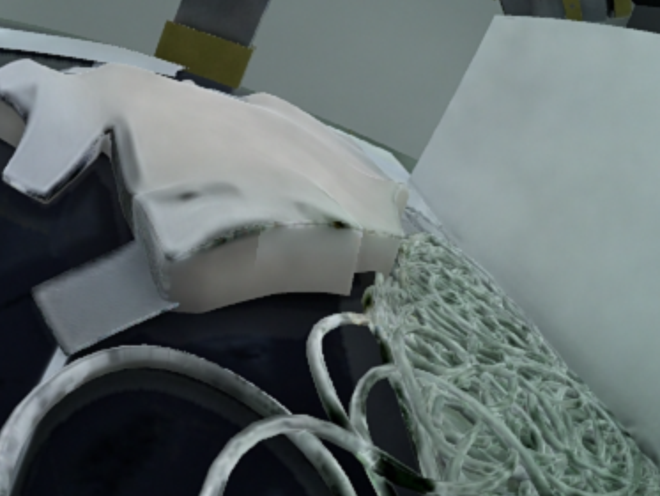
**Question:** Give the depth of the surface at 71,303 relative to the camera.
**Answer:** 0.057 meters

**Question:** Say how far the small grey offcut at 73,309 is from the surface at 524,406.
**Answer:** 0.108 meters

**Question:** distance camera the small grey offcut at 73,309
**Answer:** 0.057 meters

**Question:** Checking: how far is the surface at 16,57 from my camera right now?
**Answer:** 0.153 meters

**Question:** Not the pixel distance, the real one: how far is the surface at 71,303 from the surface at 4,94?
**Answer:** 0.081 meters

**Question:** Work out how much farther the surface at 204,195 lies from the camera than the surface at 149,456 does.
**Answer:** 0.034 meters

